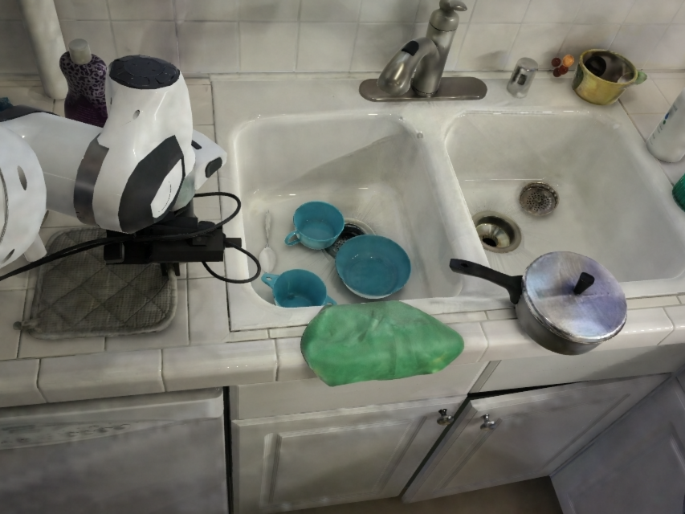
the white bottle at 667,148 depth value: 121.7 cm
the green cloth at 339,341 ↔ the white bottle at 667,148 distance: 77.4 cm
the faucet at 406,60 depth from viewpoint: 99.7 cm
measured depth of the yellow container at 605,76: 136.2 cm
